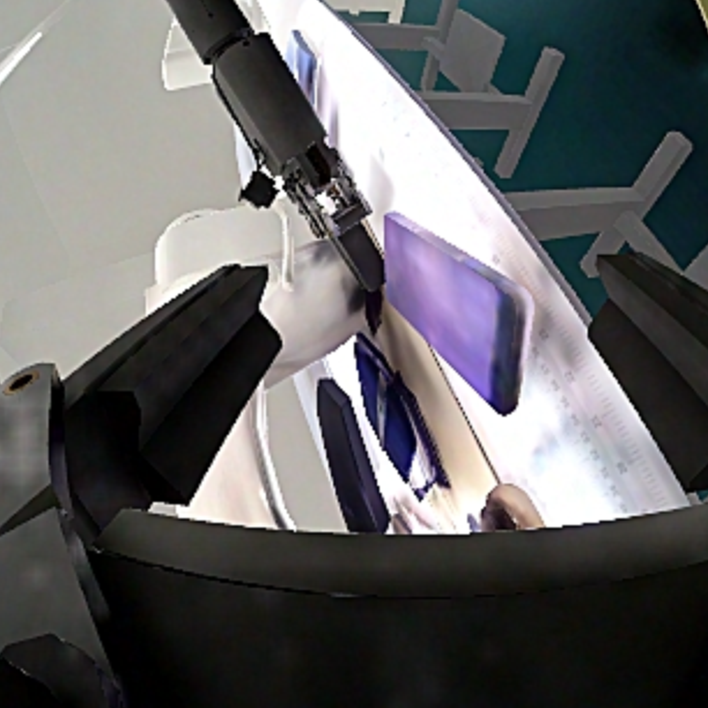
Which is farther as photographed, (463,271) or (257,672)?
(463,271)

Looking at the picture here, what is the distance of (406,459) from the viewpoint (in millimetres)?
416

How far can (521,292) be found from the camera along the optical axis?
0.181 m

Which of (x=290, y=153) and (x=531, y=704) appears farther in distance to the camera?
(x=290, y=153)

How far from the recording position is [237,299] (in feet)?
0.271

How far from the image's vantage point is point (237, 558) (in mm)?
27

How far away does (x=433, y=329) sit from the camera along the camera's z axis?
10.74 inches

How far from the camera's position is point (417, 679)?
0.018 metres

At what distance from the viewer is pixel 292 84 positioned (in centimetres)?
24.8

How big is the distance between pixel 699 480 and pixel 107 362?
0.090 metres

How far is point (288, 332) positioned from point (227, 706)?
1.146ft

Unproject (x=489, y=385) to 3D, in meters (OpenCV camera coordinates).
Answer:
(0.074, 0.017, 0.223)

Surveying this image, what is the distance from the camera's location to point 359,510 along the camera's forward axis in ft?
2.082

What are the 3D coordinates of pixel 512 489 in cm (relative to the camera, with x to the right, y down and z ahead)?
(9.2, 8.2, 23.0)

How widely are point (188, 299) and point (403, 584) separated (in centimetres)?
7.0

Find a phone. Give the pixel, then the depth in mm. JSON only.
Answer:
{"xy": [461, 295], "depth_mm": 226}

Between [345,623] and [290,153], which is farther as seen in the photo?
[290,153]

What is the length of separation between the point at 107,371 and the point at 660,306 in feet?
0.282
